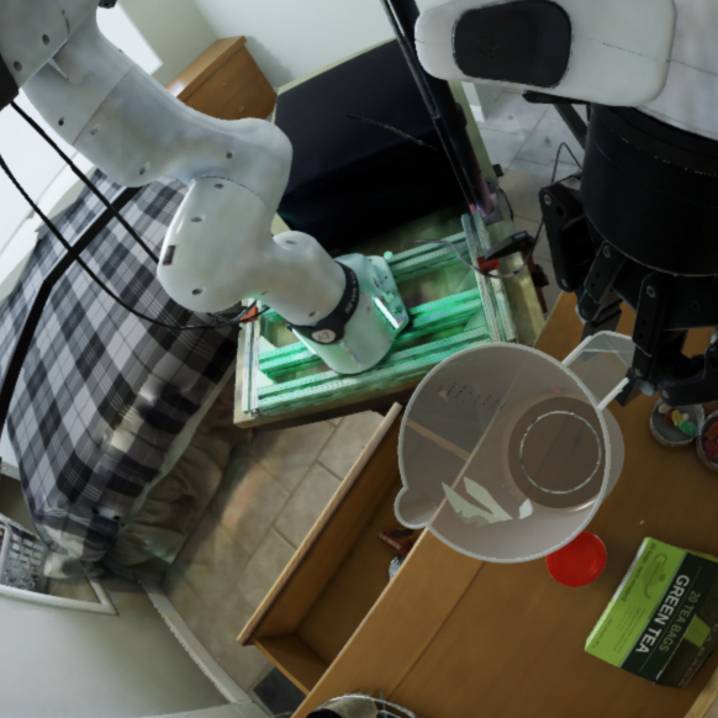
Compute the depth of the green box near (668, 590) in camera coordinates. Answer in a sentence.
I'd say 345 mm.
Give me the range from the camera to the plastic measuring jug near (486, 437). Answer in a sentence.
The depth is 361 mm.
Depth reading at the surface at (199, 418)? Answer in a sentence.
That's 1579 mm.
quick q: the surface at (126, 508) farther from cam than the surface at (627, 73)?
Yep.
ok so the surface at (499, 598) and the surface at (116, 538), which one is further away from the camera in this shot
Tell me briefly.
the surface at (116, 538)
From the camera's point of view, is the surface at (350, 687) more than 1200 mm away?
Nope.
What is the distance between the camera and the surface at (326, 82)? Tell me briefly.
948 mm, roughly.
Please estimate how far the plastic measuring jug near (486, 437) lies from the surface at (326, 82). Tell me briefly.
Around 930 mm, point to point.
